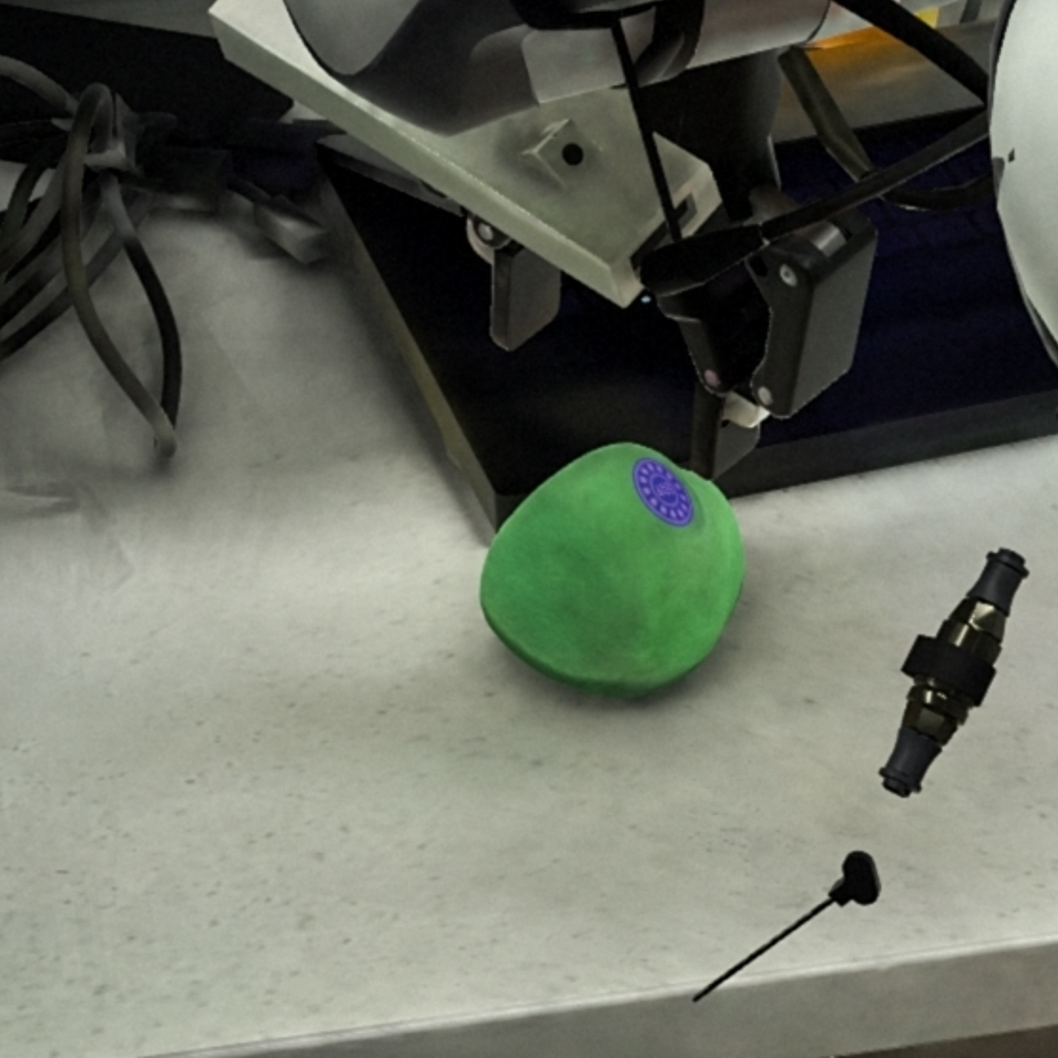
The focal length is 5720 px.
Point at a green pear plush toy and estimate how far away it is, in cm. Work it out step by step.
Location: (595, 576)
Edges: (555, 679), (675, 465)
Apparent size = sqrt((675 - 555)^2 + (679 - 465)^2) = 245 px
Physical size: about 7.0 cm
Depth = focal length * physical size / apparent size = 5720 * 7.0 / 245 = 163.4 cm
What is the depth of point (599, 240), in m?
1.362
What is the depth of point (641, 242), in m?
1.364
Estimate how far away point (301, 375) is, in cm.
179.5
